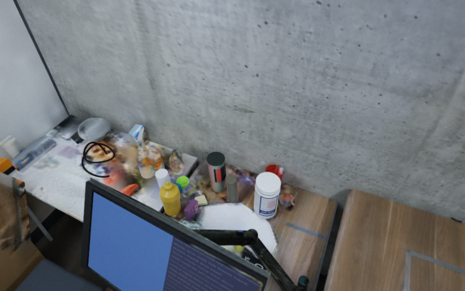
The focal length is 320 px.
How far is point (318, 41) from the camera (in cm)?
109.0
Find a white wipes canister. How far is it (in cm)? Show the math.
Location: (271, 185)
Edge pixels: (254, 194), (279, 196)
Span in the image = sqrt((279 - 254)^2 + (196 - 194)^2) = 25 px
Actual span ≈ 10.8 cm
Depth = focal length * actual span / span in the image = 320 * 10.8 / 25 = 138.2 cm
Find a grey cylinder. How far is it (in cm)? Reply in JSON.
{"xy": [232, 185], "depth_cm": 144.4}
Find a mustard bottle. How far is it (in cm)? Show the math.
Location: (168, 193)
Edge pixels: (160, 199), (179, 198)
Span in the image = sqrt((179 - 160)^2 + (199 - 198)^2) = 19 px
Actual span ≈ 8.4 cm
Depth = focal length * actual span / span in the image = 320 * 8.4 / 19 = 141.5 cm
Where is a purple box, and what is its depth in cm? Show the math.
Location: (190, 212)
Edge pixels: (185, 217), (197, 201)
Span in the image = sqrt((197 - 185)^2 + (217 - 201)^2) = 20 px
Actual span ≈ 8.8 cm
Depth = focal length * actual span / span in the image = 320 * 8.8 / 20 = 140.8 cm
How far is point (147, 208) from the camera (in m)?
0.983
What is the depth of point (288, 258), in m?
1.336
